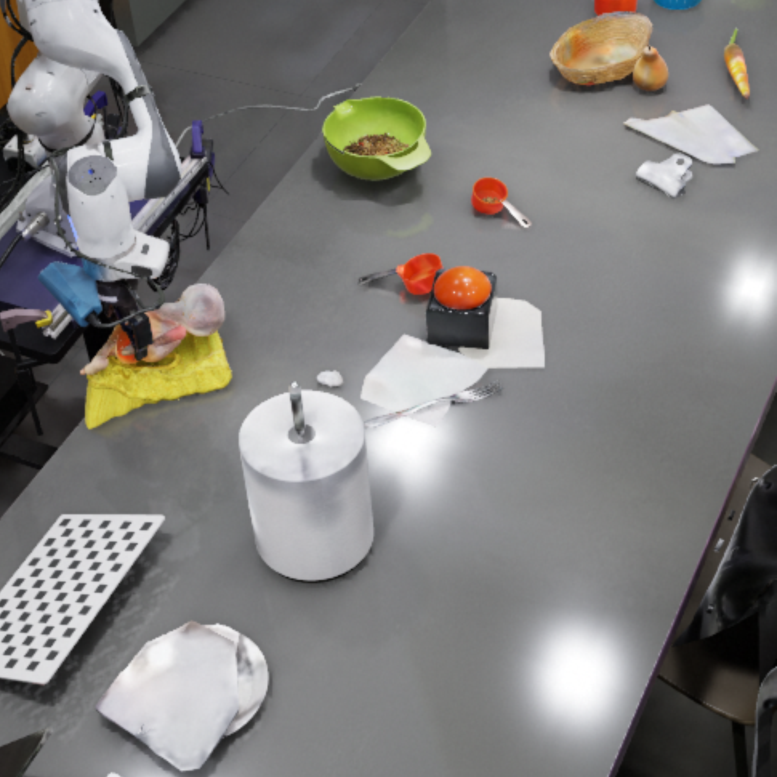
Measured from the camera, the farther of the white napkin at (x=401, y=385) and the lime green mixing bowl at (x=370, y=109) is the lime green mixing bowl.
The real width of the lime green mixing bowl at (x=370, y=109) is roughly 0.19 meters.
The width of the plate at (x=172, y=705) is about 0.17 meters.
The checkered calibration board sits 2.10 meters from the camera.
As the crow flies, the white napkin at (x=401, y=385) to the checkered calibration board at (x=28, y=617) is 0.69 meters.
From the lens, the plate at (x=172, y=705) is about 1.96 meters away.
